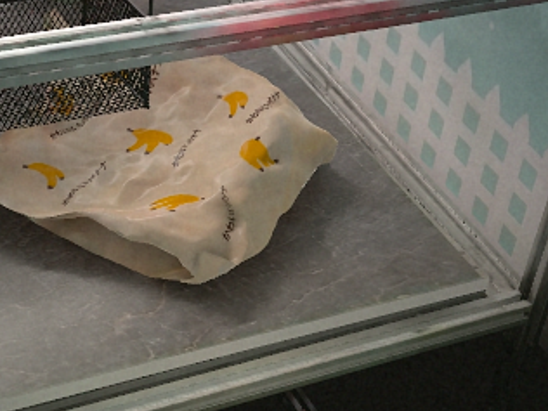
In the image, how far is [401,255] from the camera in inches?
70.17

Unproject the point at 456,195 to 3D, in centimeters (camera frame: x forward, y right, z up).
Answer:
(194.4, 23.0, 1.3)

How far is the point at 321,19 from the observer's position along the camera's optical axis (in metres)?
1.36

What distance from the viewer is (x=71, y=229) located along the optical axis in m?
1.72

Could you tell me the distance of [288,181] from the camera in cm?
176.9

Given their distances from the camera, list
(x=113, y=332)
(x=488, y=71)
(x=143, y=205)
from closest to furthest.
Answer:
(x=113, y=332) < (x=143, y=205) < (x=488, y=71)

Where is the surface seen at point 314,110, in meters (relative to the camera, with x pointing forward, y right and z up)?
(1.995, 0.053, 0.124)

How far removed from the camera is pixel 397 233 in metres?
1.81

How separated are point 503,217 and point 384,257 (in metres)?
0.18

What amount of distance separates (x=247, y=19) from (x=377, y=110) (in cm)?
77.1

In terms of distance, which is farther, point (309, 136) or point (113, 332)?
point (309, 136)

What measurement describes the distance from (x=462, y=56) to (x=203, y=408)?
56.2 centimetres

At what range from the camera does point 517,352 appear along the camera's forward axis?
184.2 centimetres

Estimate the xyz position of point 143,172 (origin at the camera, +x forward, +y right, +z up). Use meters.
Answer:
(1.765, -0.151, 0.038)

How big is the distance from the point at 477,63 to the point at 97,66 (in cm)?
70.1

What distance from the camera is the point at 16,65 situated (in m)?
1.23

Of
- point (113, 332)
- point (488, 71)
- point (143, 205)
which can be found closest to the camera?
point (113, 332)

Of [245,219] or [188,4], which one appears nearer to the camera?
[245,219]

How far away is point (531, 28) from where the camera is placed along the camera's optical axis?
5.722 ft

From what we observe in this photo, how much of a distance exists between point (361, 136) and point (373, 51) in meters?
0.12

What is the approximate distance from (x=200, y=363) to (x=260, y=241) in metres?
0.17

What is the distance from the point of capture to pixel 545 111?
1752mm
